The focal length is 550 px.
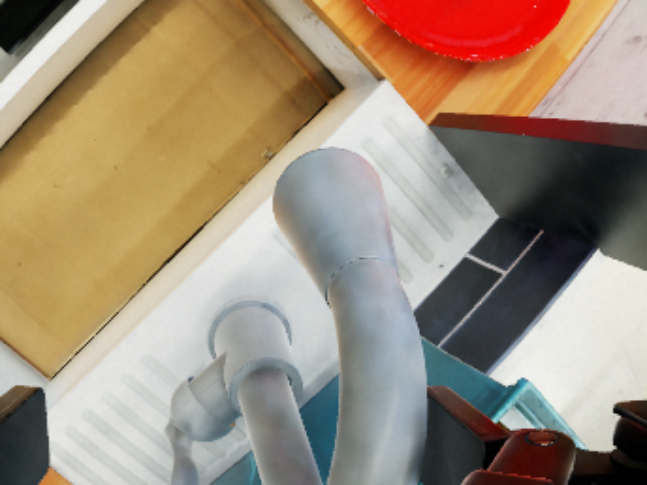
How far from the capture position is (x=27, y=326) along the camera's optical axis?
37.4 cm

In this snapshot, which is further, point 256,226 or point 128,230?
point 128,230

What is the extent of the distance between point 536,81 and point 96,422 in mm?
357

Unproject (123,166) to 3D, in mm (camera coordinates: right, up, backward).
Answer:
(-142, 53, -369)

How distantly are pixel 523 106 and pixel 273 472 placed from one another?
0.897ft

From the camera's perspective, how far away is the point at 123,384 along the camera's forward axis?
311 millimetres

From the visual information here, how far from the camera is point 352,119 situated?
1.025 ft

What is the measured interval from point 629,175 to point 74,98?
0.338 meters

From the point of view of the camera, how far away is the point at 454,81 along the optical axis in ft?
1.059

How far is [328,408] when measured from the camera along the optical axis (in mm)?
267

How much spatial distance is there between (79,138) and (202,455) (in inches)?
9.18

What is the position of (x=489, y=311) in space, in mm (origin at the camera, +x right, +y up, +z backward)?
(90, -38, -289)

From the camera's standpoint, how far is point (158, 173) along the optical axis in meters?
0.380

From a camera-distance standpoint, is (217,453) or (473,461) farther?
(217,453)

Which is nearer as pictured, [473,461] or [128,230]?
[473,461]

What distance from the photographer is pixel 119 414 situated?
31.5 cm

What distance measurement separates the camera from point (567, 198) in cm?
24.4
